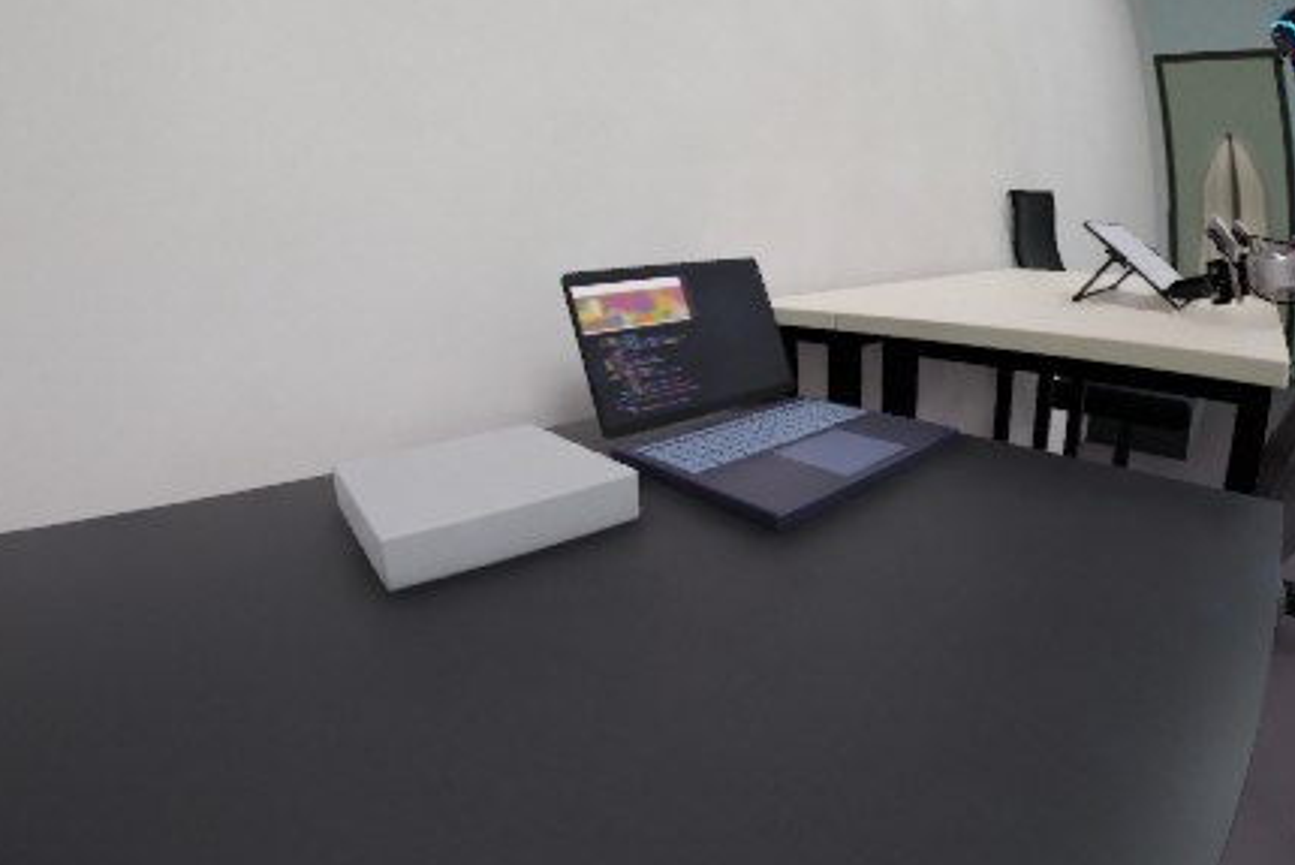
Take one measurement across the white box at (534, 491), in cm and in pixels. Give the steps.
Actual size ≈ 23.2 cm
Edge pixels: (353, 529), (634, 471)
Apparent size = √((634 − 353)² + (529 − 471)²) = 287 px
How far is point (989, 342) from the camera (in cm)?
61.5
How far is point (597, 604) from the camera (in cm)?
40.6
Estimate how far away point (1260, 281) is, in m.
0.480
